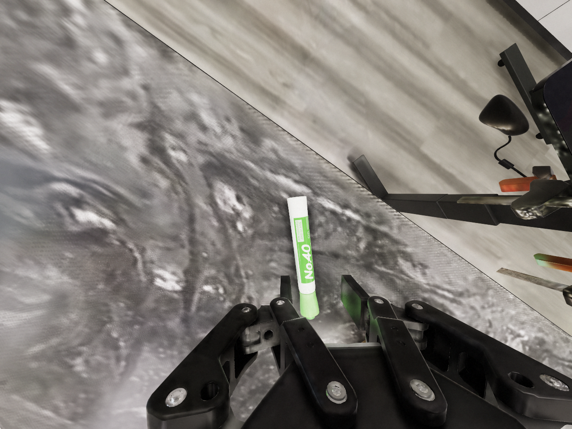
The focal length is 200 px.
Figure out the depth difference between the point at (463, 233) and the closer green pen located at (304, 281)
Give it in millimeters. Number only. 1066
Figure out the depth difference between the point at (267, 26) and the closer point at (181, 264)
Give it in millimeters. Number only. 871
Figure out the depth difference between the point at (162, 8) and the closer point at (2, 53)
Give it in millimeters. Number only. 863
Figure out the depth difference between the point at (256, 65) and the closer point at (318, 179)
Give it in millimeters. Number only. 890
